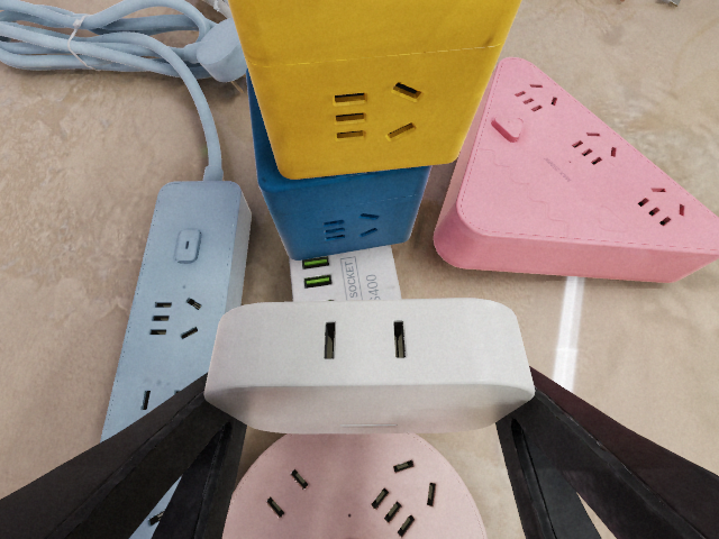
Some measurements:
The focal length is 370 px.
0.1 meters — is the light blue power strip cord at (142,40) closer than that to the camera?
no
Camera distance of the pink triangular power strip at (524,193) (metres)?
Maybe 0.171 meters.
camera to the blue cube adapter at (311,203) distance pls
Give it in metres.
Roughly 0.129 meters.
Need depth of the white charger plug at (335,352) from the camera. Give it in metres.
The camera is 0.066 meters from the white charger plug at (335,352).
Is it the spot at (290,147) or the spot at (416,460) that's closer to the camera?
the spot at (290,147)
Would you say the spot at (683,225) lies more than 0.1 meters from where the camera is?
yes
How far is the spot at (384,518) beyond the spot at (309,83) as seen from the camera (metres)?
By about 0.054 meters.
farther from camera: the spot at (97,325) than the spot at (294,44)?
yes
